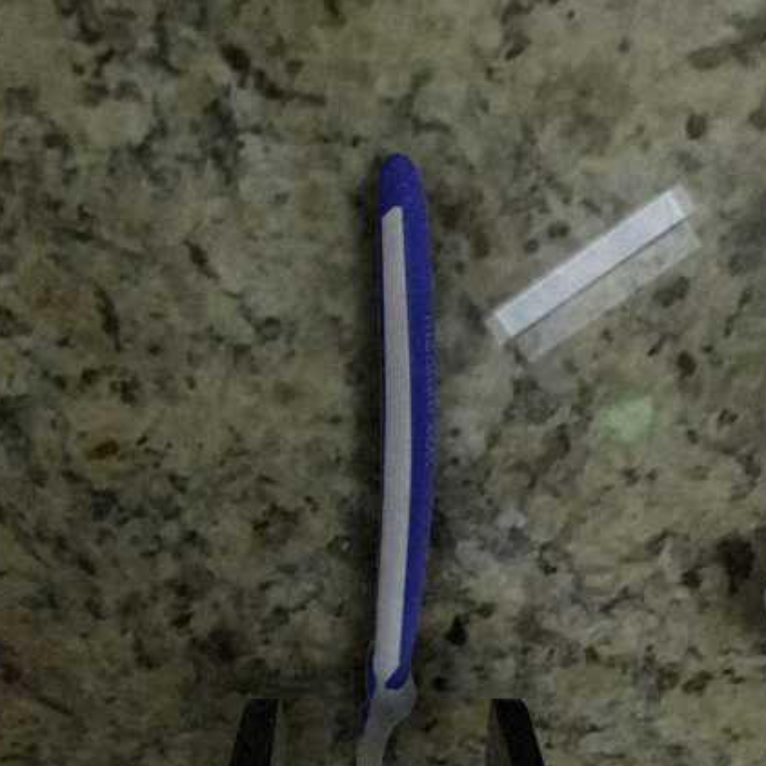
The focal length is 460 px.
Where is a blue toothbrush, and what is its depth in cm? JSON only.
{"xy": [410, 237], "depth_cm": 8.1}
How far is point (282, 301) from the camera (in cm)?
9.5
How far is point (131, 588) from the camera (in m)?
0.107
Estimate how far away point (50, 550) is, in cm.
10.6
